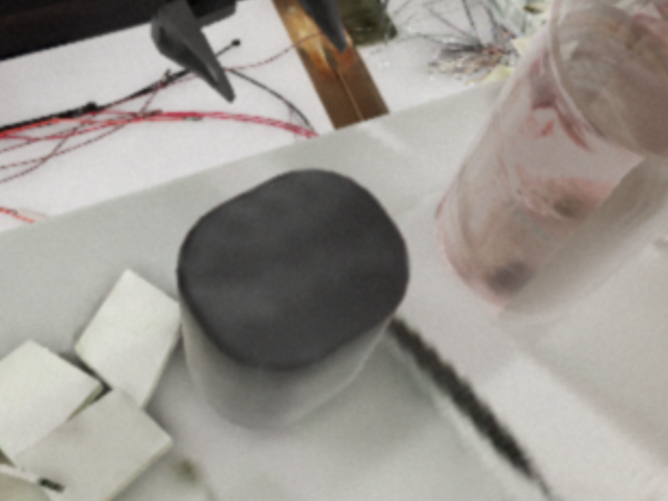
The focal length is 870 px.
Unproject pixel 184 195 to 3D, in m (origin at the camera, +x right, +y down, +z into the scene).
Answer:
(-0.069, -0.026, 0.427)

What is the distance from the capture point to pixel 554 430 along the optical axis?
0.404m

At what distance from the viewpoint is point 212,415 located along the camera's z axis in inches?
15.31

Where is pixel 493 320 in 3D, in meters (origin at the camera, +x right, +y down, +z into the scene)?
(0.079, 0.035, 0.422)

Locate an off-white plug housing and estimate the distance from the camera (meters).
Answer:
(107, 448), 0.366 meters

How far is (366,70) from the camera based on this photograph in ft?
2.940

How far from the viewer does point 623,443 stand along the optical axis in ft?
1.332

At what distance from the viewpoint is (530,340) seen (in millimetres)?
421

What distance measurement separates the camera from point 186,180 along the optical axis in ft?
1.411

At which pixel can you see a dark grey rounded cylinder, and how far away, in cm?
(299,251), 30.6 cm

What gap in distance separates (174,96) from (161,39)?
160 millimetres

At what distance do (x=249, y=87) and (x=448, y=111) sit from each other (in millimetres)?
439

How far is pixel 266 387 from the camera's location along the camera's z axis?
0.312 meters

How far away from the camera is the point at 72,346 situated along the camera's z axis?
393 millimetres
